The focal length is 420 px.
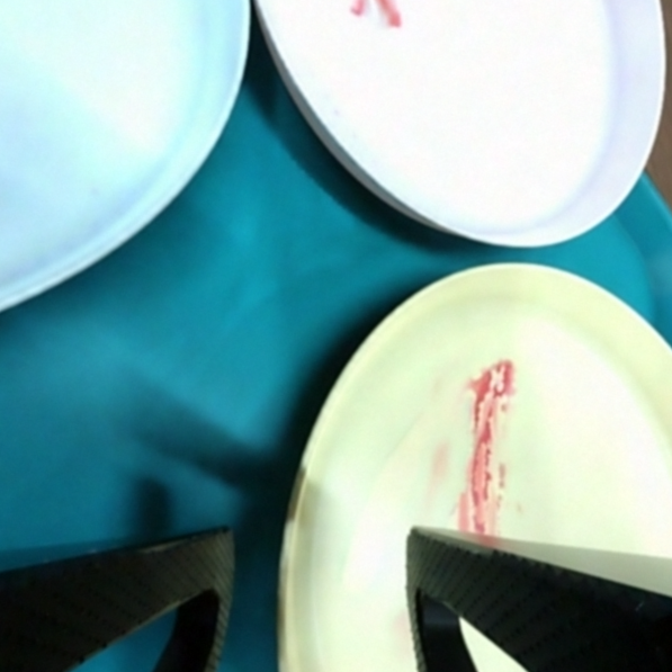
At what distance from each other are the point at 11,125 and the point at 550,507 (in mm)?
188

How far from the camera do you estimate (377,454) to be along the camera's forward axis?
0.127 meters

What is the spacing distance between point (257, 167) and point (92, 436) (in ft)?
0.284

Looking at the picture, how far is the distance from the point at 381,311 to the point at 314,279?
26mm

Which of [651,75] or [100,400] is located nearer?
[100,400]

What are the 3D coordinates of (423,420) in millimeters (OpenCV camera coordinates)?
(28, 27, 135)

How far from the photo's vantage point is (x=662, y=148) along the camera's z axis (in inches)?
10.65

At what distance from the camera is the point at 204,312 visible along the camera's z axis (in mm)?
114

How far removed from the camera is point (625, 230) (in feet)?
0.740

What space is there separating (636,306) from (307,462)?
0.212 m

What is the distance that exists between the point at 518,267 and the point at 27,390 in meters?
0.142

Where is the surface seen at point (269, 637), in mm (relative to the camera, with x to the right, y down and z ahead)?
(-17, 79, 110)

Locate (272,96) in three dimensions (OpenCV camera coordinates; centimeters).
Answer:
(-2.0, -7.7, 13.3)

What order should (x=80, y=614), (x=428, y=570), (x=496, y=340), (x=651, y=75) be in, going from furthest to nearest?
(x=651, y=75)
(x=496, y=340)
(x=428, y=570)
(x=80, y=614)

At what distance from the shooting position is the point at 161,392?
4.17 inches

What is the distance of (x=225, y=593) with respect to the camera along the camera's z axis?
0.078 meters

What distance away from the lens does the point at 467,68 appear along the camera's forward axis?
16.0 cm

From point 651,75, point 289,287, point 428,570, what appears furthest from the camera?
point 651,75

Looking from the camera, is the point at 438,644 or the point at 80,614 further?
the point at 438,644

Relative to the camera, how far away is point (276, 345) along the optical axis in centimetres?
12.2

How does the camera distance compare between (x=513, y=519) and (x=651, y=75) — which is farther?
(x=651, y=75)

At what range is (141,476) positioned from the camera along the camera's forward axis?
3.99 inches

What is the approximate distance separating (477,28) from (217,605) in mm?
204
